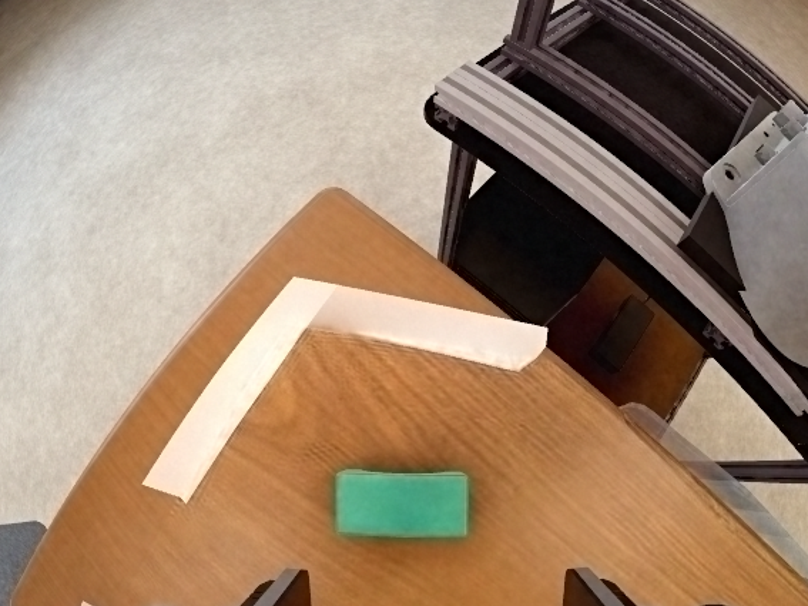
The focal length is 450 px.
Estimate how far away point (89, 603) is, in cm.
19.0
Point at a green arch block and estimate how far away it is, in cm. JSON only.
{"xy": [443, 511], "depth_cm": 18.9}
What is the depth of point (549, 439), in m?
0.227
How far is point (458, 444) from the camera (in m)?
0.225
